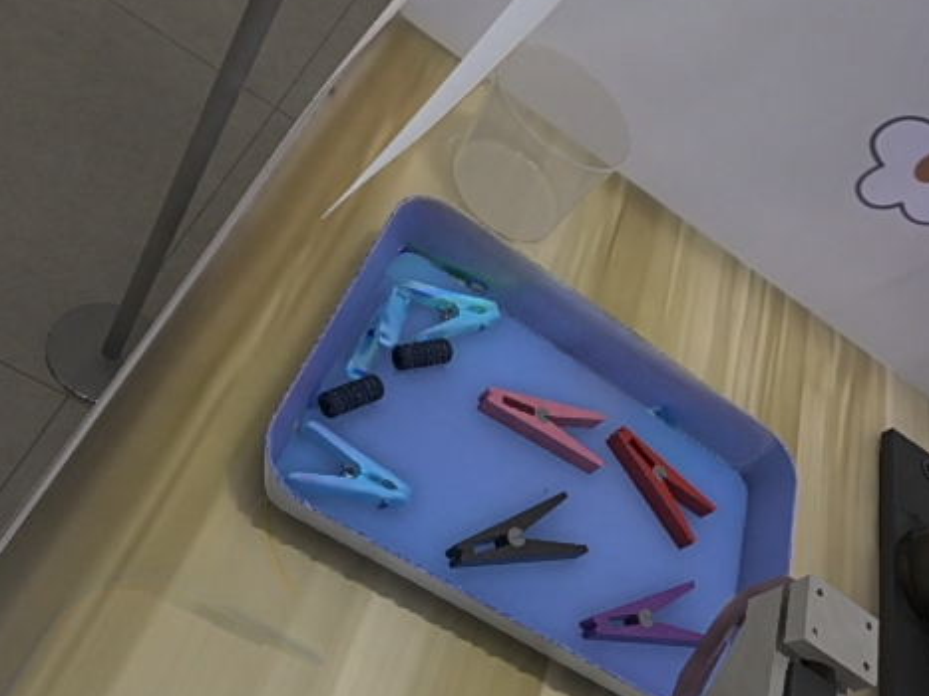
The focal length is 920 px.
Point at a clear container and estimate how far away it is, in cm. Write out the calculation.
Pixel: (500, 160)
Edges: (469, 207), (597, 79)
Apparent size = √((597 − 469)² + (207 − 79)²) = 181 px
True size ≈ 10.3 cm
Depth = focal length × true size / apparent size = 920 × 10.3 / 181 = 52.4 cm
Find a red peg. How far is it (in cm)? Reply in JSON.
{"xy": [641, 456], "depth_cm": 50.2}
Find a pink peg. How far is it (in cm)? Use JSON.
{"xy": [514, 408], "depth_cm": 46.1}
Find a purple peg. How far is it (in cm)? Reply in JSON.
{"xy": [643, 627], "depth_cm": 44.5}
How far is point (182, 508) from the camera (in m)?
0.363
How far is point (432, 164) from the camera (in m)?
0.527
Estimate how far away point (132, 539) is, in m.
0.348
